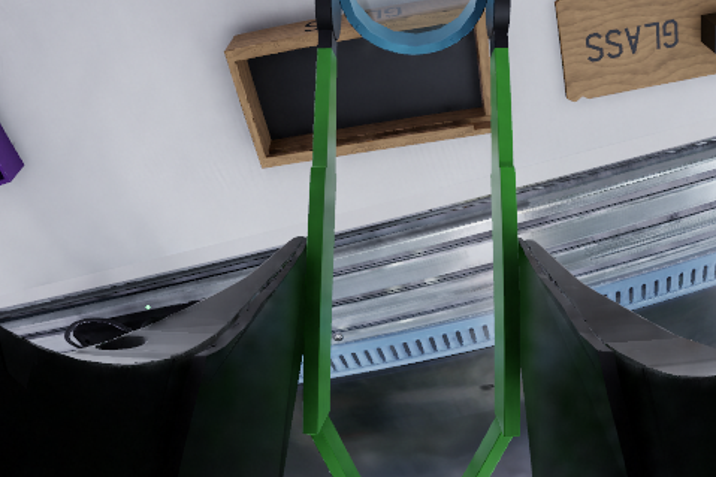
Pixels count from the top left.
Left/right offset of pixel 674,127 with respect to the end effector? Roughly is fine.
Answer: right: 18 cm
Left/right offset of the sliding lid seen at 689,44 with respect to the end effector? Roughly is fine.
Answer: right: 17 cm
Left/right offset of pixel 570,214 with respect to the end effector? Roughly is fine.
Answer: right: 11 cm
what depth is the sliding lid seen at 689,44 at
Roughly is fine.
Answer: 32 cm
From the fingertips, how far forward (along the gripper axis) is pixel 674,127? Roughly is fine.
Answer: 18 cm
Ignoring left-right and up-down, how far ahead of the fingers along the gripper's pointing direction is pixel 570,214? Roughly is fine.
Answer: 16 cm
